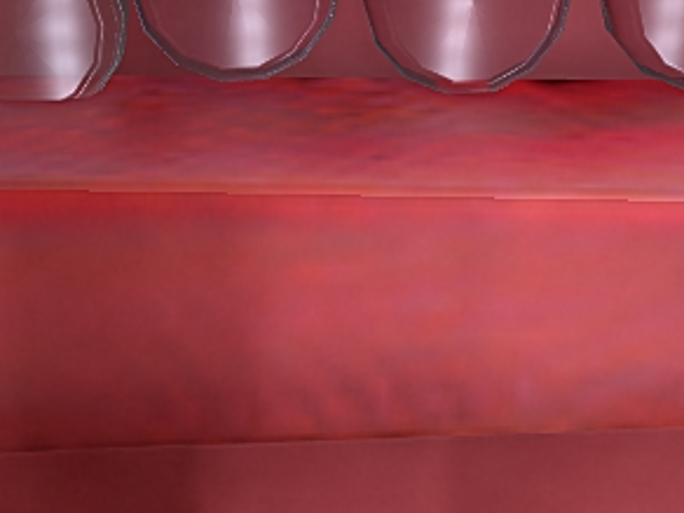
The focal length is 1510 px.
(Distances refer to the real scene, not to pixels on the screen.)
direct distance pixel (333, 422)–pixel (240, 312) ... 0.9 cm
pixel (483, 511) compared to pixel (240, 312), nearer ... Pixel (240, 312)
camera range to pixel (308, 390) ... 9.2 cm
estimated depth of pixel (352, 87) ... 10.7 cm
